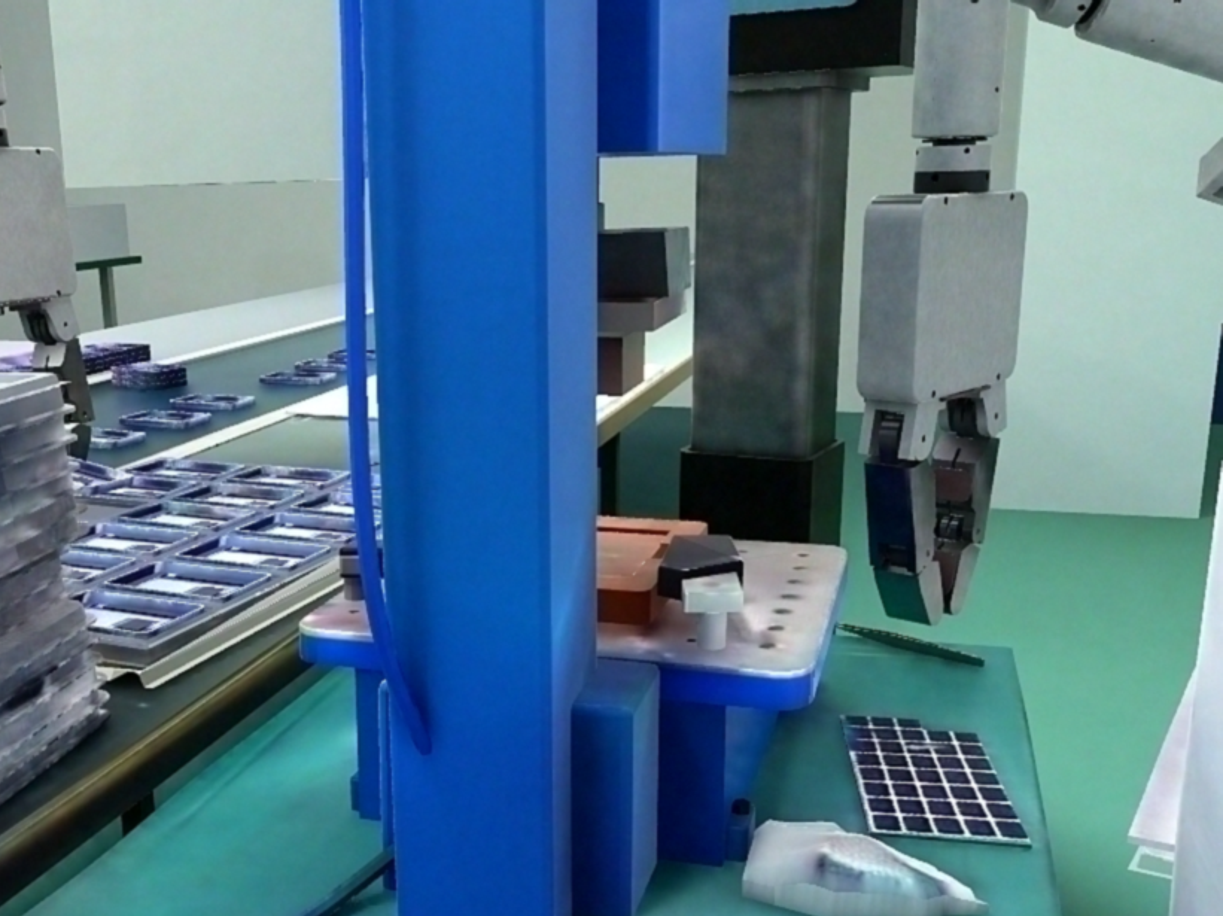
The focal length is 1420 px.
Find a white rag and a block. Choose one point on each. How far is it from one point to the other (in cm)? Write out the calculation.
White rag: at (843, 864), depth: about 65.3 cm
Block: at (717, 580), depth: about 70.4 cm
Gap across the image: about 14.0 cm
Depth gap = 70.4 - 65.3 = 5.1 cm
Distance = sqrt(gap across the image^2 + depth gap^2) = sqrt(14.0^2 + 5.1^2) = 14.9 cm
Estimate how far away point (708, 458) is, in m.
1.468
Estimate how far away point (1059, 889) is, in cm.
215.9
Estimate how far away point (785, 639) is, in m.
0.708
